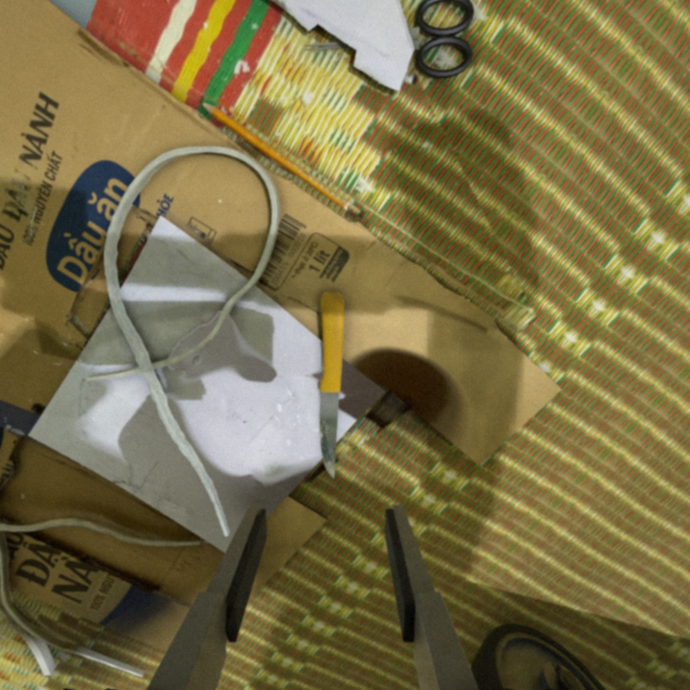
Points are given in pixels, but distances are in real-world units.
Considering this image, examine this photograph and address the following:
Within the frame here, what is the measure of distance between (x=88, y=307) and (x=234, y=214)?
6.59 inches

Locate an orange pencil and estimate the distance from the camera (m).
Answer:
[251, 138], 0.305 m

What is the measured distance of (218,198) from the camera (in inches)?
12.41

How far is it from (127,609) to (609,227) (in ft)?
2.200

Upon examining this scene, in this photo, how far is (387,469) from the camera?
401 millimetres

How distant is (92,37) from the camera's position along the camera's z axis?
0.283 metres

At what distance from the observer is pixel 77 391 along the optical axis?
35.7 cm

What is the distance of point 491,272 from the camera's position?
13.60 inches

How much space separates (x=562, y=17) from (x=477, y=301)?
230 mm

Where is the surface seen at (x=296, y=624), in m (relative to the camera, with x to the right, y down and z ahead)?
(-0.062, 0.356, 0.459)

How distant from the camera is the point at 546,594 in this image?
452 mm

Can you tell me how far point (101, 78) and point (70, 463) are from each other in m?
0.367

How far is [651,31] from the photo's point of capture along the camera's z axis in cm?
29.7

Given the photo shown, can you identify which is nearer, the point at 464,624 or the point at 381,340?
the point at 381,340

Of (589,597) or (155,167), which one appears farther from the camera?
(589,597)

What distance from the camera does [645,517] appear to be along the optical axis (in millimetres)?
423

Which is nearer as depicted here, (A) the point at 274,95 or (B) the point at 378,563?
(A) the point at 274,95

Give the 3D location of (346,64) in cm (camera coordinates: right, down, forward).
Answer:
(0.1, -22.8, 29.9)

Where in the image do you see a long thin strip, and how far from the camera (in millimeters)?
[186, 451], 353 millimeters
